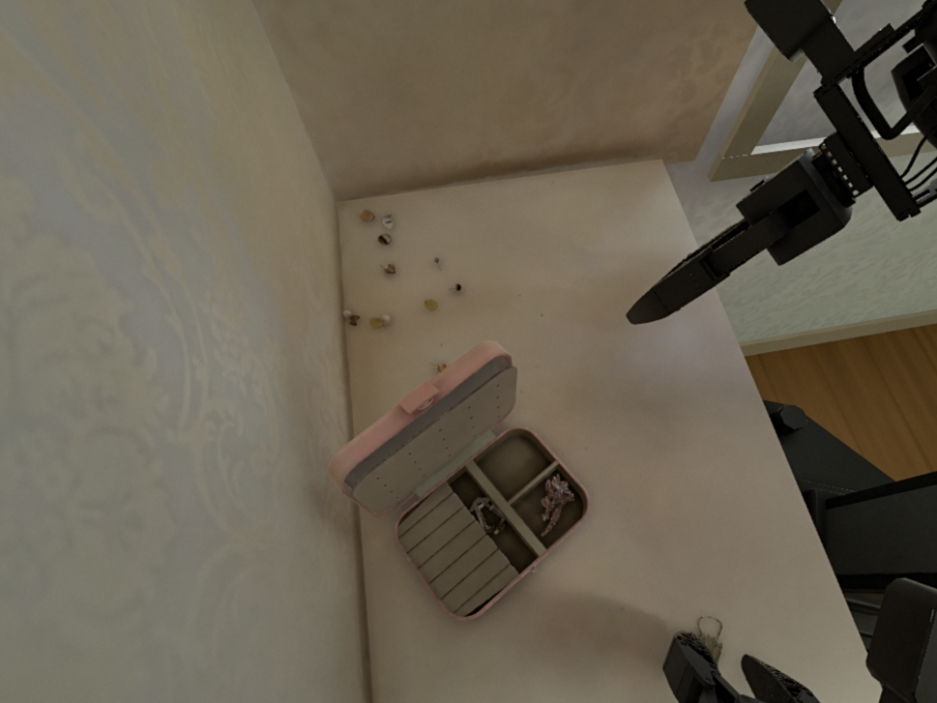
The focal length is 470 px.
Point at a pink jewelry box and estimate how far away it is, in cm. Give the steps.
Location: (453, 467)
Opposite edges: (396, 543), (533, 431)
Span in pixels = √((533 - 396)² + (543 - 431)²) = 177 px
True span ≈ 16.1 cm
Distance from the camera = focal length × true span / span in pixels = 470 × 16.1 / 177 = 42.8 cm
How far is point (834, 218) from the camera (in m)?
0.305
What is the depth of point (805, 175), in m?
0.303
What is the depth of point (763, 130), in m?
0.592
